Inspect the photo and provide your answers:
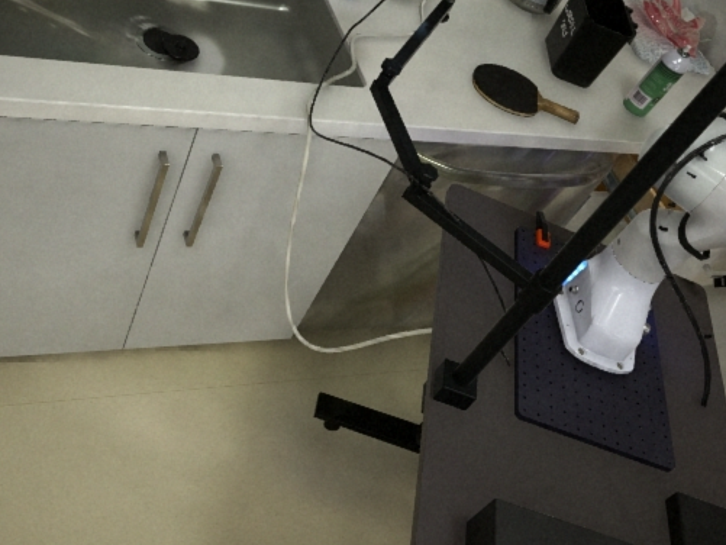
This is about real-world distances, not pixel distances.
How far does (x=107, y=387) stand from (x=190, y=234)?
1.870ft

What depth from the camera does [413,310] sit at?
236.3 centimetres

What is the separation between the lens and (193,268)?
6.052 feet

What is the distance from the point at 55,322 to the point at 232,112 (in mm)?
674

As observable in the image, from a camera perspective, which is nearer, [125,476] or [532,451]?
[532,451]

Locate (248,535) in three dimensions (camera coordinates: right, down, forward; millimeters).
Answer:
(-263, 604, 1961)

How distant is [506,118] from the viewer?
183.9cm

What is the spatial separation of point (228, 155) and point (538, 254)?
0.629 m

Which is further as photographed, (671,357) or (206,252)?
(206,252)

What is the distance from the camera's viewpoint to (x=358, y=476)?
85.62 inches

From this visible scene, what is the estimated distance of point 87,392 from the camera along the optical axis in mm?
2022

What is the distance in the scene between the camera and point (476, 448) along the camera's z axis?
1353 millimetres

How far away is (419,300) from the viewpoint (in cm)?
232.4

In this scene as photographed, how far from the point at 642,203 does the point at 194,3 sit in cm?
112.9

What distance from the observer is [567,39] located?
1983 mm

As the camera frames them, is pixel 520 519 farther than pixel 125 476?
No

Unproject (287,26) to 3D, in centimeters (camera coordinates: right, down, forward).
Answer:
(-17.4, -56.6, 198.2)
